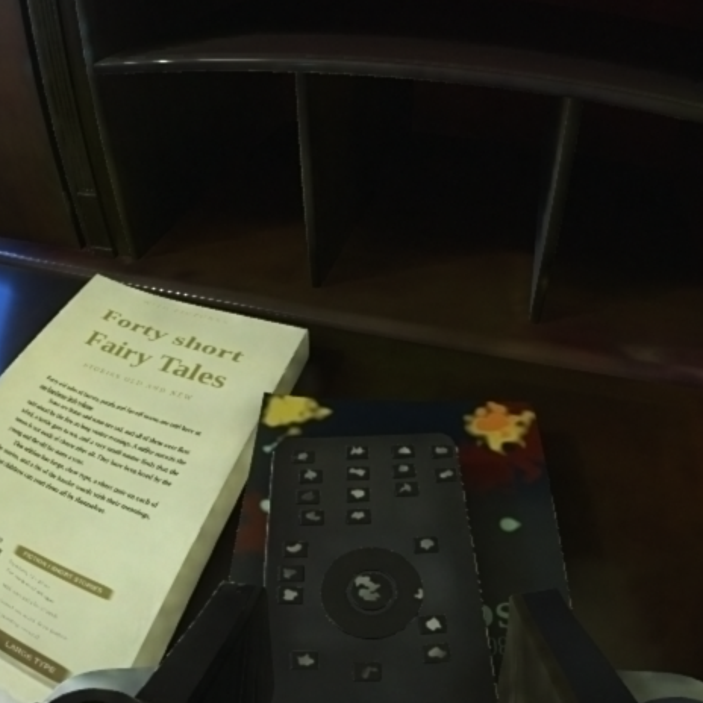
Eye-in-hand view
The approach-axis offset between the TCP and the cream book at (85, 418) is 0.133 meters.
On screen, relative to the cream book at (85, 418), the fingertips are lower.
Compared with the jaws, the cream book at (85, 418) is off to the left.
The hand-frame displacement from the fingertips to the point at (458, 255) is 0.039 meters to the right, 0.104 meters up and 0.257 meters forward.
